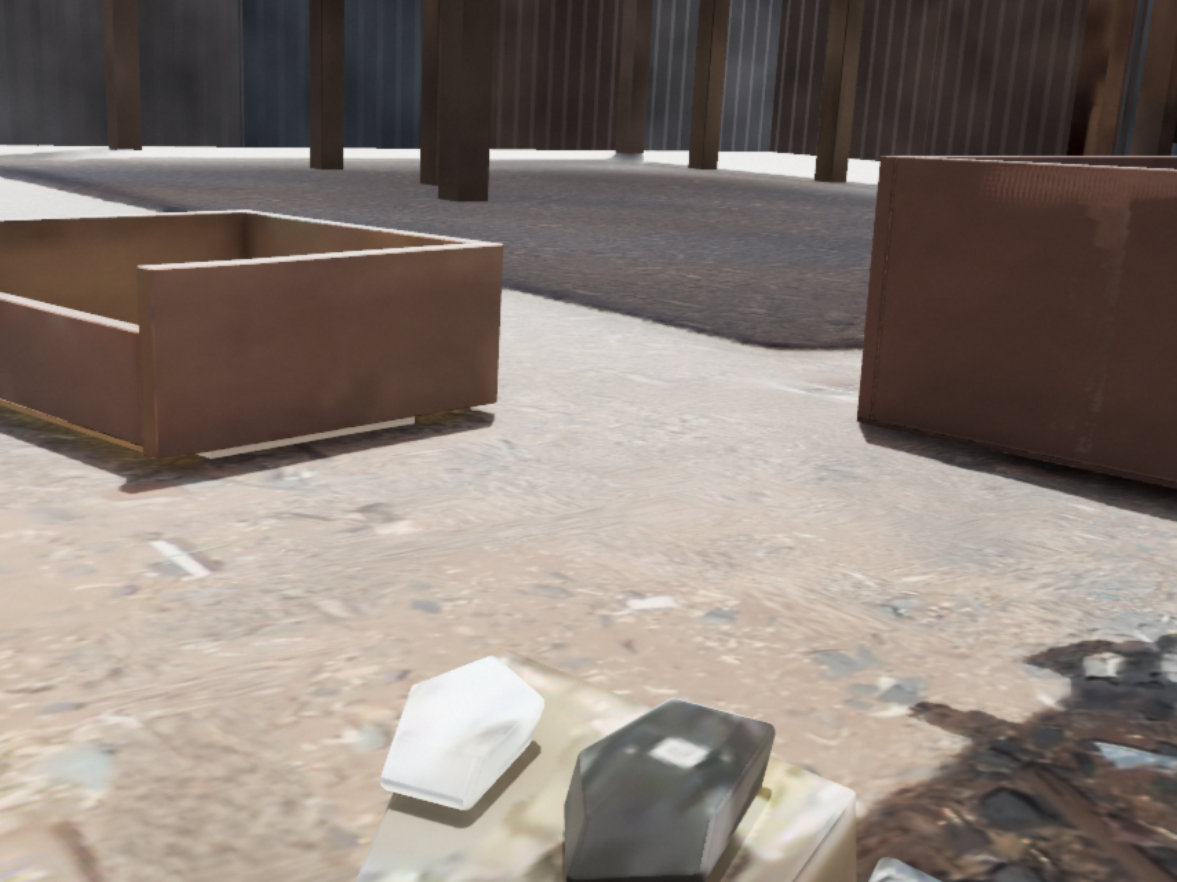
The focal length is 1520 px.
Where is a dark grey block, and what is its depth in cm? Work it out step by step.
Position in the image: (644, 806)
Edge pixels: (570, 780), (739, 824)
Size in the image = √((739 - 570)² + (824 - 780)²) = 175 px
Physical size ≈ 4.8 cm
Depth = focal length × physical size / size in the image = 1520 × 4.8 / 175 = 41.7 cm
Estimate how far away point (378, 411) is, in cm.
114.7
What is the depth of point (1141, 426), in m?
1.074
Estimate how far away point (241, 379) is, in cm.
104.7
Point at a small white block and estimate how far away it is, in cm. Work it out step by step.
Position in the image: (465, 720)
Edge pixels: (404, 710), (522, 751)
Size in the image = √((522 - 404)² + (751 - 710)²) = 125 px
Physical size ≈ 3.9 cm
Depth = focal length × physical size / size in the image = 1520 × 3.9 / 125 = 47.4 cm
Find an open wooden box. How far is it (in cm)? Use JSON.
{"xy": [90, 328], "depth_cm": 104.9}
